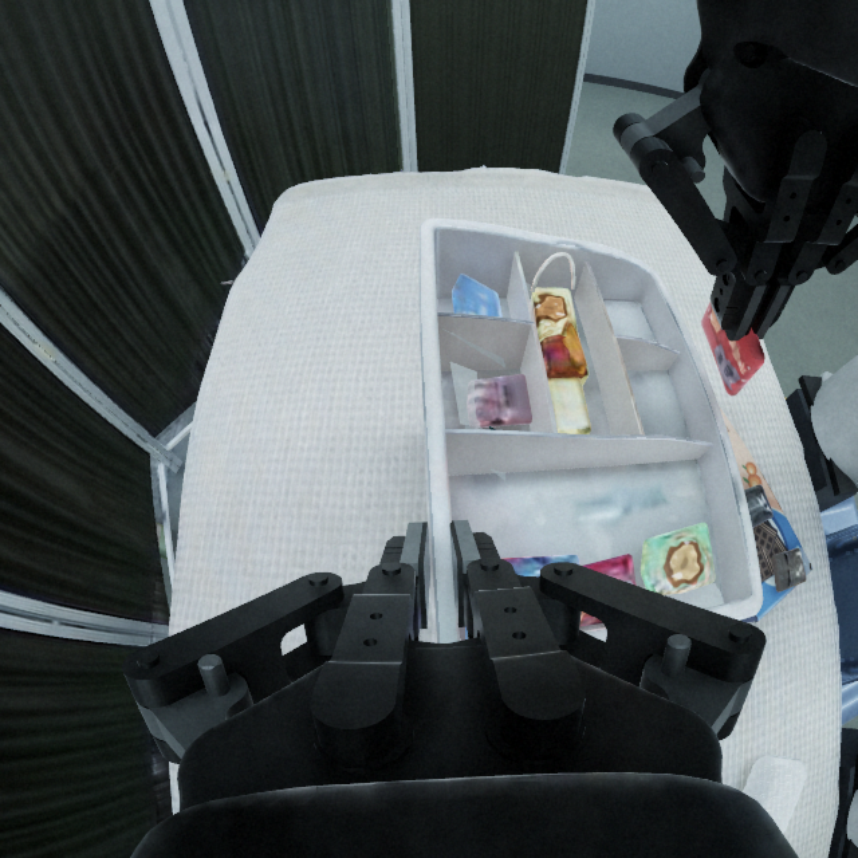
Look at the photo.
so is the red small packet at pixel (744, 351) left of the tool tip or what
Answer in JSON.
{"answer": false}

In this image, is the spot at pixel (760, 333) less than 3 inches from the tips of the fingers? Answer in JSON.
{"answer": false}

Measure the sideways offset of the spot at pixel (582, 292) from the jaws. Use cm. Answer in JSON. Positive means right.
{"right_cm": 8.9}

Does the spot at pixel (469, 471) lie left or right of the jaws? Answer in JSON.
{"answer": "right"}

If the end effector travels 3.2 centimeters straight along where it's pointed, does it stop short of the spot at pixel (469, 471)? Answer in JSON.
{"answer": true}

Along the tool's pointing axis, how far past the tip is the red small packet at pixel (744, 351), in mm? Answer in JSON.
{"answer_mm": 14}

